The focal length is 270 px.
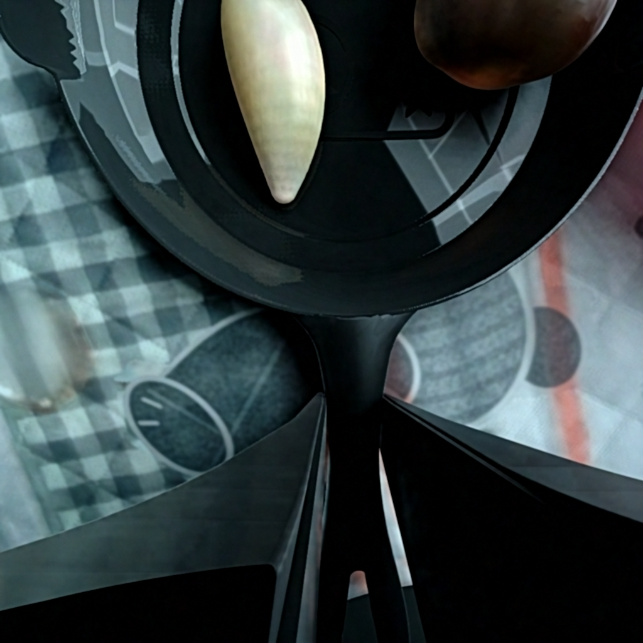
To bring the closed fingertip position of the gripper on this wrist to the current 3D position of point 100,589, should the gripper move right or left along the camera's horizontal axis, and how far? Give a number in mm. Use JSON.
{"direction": "left", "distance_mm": 26}

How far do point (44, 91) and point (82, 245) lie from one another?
49 millimetres

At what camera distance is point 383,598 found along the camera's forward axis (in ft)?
0.27

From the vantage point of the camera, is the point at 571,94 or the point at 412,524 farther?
the point at 571,94

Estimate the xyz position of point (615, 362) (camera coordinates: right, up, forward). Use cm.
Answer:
(11.3, -1.6, 10.3)

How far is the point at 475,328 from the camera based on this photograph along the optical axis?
0.333 feet

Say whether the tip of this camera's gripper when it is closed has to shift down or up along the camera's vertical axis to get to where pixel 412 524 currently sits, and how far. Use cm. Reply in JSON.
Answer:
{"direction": "down", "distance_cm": 1.7}

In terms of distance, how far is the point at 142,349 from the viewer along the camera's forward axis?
0.334 ft

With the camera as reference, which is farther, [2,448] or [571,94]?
[2,448]

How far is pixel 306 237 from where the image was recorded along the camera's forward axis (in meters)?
0.09

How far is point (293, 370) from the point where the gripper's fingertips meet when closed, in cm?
2.4

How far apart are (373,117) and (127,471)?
16.1 centimetres

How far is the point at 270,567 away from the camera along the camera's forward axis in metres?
0.03

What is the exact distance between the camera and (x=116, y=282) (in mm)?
97

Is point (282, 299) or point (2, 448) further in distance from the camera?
point (2, 448)

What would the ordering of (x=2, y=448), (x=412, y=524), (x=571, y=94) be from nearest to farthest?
(x=412, y=524) → (x=571, y=94) → (x=2, y=448)

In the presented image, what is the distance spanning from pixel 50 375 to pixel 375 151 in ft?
0.47

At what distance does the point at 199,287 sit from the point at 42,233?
57mm

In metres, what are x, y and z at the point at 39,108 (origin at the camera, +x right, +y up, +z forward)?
(-0.093, 0.070, 0.088)

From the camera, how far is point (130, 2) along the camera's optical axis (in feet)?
0.26

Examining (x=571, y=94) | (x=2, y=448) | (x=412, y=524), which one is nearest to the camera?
(x=412, y=524)

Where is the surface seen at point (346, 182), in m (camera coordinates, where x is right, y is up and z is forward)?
(0.008, 0.047, 0.089)

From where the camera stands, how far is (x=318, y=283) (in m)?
0.09

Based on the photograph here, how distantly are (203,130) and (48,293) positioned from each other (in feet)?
0.27

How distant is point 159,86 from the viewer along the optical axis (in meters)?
0.08

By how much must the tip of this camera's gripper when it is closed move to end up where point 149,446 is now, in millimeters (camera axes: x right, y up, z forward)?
(-78, -21, 12)

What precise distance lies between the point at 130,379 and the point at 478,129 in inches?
5.99
